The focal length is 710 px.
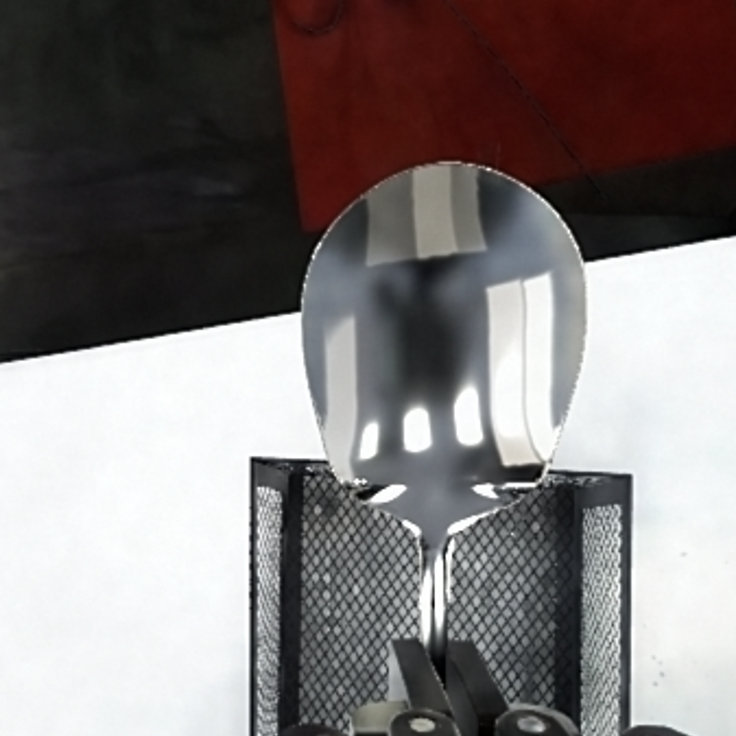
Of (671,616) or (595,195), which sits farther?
(595,195)

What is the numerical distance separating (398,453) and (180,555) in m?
0.122

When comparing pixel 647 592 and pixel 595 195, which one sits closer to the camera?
pixel 647 592

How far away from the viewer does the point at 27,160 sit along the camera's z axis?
1105 mm

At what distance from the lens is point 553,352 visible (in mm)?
164

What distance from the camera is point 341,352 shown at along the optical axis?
0.170 m

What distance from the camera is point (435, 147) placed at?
3.492 ft

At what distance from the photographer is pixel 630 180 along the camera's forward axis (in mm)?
1038

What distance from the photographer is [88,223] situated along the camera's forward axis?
1.078 m

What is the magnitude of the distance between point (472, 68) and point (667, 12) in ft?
0.839

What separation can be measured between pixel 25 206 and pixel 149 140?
215 mm

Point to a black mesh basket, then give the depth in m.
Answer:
(263,477), 0.207 m

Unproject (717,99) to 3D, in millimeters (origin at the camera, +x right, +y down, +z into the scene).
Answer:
(446, -334, 1052)

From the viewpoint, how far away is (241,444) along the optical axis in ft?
0.849

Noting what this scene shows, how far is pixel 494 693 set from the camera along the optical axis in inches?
5.19

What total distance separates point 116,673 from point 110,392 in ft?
0.353

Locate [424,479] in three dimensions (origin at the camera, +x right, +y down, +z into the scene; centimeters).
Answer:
(1.3, 2.7, 16.9)

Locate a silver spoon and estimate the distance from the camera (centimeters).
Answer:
(470,250), 17.0 centimeters

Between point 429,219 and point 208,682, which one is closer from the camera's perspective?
point 429,219
